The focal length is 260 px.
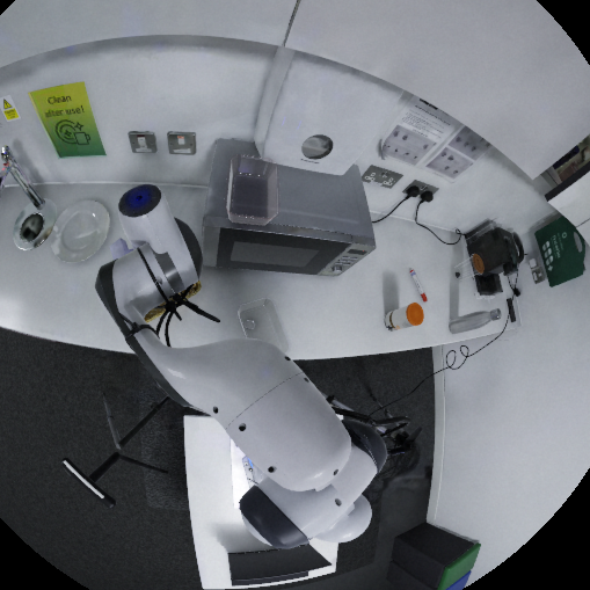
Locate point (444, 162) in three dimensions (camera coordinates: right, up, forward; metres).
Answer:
(0.532, 0.438, 0.705)

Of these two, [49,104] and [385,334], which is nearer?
[49,104]

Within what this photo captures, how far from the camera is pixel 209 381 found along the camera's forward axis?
236 millimetres

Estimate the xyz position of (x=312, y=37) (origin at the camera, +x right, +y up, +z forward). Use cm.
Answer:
(2.5, 26.6, 17.1)

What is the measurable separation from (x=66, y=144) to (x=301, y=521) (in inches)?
41.01

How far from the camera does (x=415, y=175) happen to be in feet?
2.59

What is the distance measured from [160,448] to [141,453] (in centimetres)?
13.7

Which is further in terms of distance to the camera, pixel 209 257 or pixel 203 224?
pixel 209 257

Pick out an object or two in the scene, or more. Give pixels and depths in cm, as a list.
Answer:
- clear plastic container (252, 206): 54.8 cm
- white plate (81, 220): 61.9 cm
- black coffee machine (502, 257): 98.3 cm

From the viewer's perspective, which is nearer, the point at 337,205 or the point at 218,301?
the point at 337,205

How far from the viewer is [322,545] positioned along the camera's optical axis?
744 millimetres

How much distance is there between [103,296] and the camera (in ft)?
0.93

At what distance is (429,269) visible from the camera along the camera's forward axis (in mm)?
1046

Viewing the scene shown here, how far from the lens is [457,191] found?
86.7cm

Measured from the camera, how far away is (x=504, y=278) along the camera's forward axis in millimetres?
1303

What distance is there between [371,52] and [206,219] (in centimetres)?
44.2

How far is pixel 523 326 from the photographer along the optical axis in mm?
1249

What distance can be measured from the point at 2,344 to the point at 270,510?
218.8 cm
